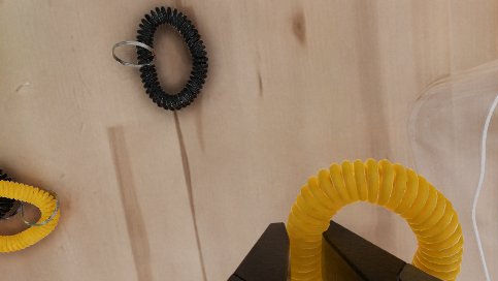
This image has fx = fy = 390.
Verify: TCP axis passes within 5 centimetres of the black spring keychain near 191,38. no
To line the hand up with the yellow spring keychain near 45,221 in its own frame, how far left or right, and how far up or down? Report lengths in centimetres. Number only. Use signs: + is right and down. -14, 5
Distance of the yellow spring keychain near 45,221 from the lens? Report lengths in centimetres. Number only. 24
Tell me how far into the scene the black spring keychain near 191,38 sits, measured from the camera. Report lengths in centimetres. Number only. 23
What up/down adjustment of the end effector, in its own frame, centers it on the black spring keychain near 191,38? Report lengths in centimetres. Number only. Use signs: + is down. -5
